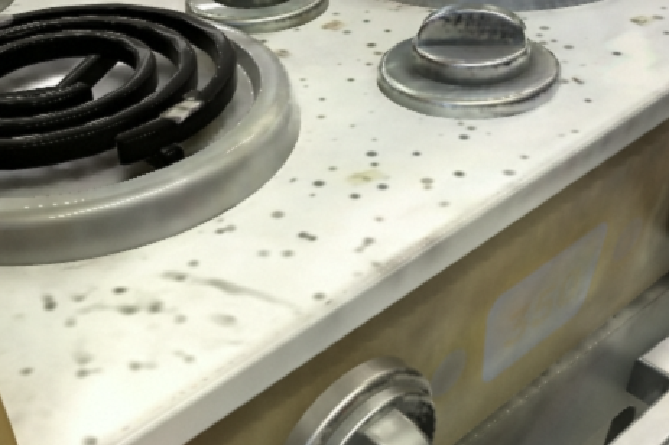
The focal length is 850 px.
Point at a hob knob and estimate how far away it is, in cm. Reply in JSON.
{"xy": [478, 33], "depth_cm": 24.3}
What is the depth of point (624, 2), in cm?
29.0
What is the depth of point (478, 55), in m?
0.240
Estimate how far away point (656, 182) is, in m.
0.278
